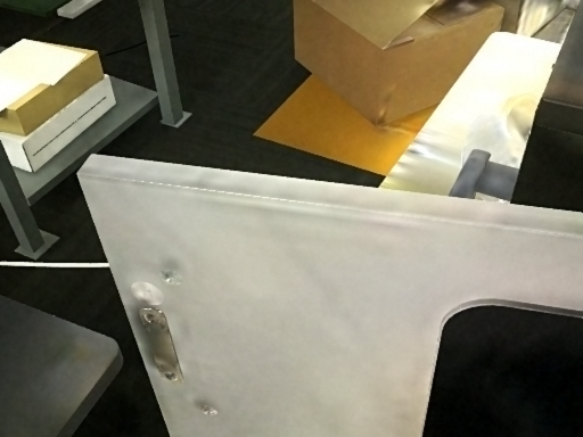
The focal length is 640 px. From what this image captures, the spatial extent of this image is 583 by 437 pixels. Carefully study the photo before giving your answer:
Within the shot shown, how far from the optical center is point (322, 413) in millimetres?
231

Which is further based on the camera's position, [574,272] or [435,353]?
[435,353]

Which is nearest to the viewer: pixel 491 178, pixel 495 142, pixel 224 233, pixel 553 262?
pixel 553 262

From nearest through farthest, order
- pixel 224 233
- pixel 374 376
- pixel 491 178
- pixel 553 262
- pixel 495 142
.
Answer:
pixel 553 262 → pixel 224 233 → pixel 374 376 → pixel 491 178 → pixel 495 142

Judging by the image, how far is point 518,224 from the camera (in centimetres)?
15.3

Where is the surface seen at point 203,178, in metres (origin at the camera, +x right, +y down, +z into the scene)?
(-0.024, -0.011, 0.171)

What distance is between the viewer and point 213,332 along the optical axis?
0.212 meters

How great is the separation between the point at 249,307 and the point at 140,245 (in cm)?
3.9

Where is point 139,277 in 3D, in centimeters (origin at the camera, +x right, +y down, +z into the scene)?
(-4.8, 1.9, 20.1)

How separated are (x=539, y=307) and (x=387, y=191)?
50mm

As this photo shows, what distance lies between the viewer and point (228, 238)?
0.178 meters

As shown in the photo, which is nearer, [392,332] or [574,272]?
[574,272]

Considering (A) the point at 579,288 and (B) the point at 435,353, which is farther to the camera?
(B) the point at 435,353

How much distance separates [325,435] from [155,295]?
0.089 metres

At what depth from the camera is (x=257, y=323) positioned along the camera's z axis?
20.3cm

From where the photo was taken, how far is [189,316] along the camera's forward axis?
0.209 metres

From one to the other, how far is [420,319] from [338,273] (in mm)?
28

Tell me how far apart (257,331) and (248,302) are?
0.58 inches

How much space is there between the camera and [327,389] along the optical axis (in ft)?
0.720

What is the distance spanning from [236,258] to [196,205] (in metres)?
0.021

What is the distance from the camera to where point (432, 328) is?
0.603ft

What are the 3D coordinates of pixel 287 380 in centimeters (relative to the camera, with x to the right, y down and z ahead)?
(-0.1, 5.7, 22.2)

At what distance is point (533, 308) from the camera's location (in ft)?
0.544
